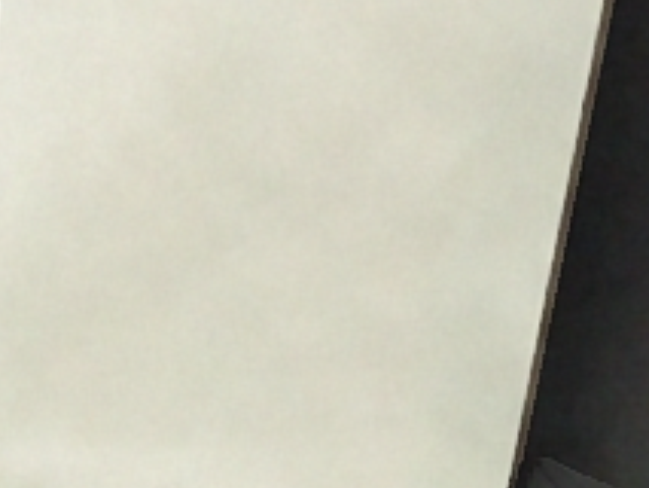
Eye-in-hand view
Tell me: pixel (x=549, y=340) or pixel (x=437, y=108), which is nearer the camera?
Answer:
Pixel (x=437, y=108).
Distance of pixel (x=83, y=50) from the lens?
Answer:
About 15.6 cm.
Depth reading at pixel (x=464, y=443)?
Answer:
About 15.6 cm.
What depth would a depth sensor at the camera report for pixel (x=290, y=428)?
Answer:
About 16.0 cm.
distance pixel (x=163, y=114) and pixel (x=549, y=340)
Answer:
About 5.6 cm.
Not the pixel distance, the real one: how far is pixel (x=290, y=428) from pixel (x=464, y=443)?
Answer:
About 1.8 cm.
From this vantage point, how far off is pixel (x=534, y=340)?
Answer:
About 15.2 cm.
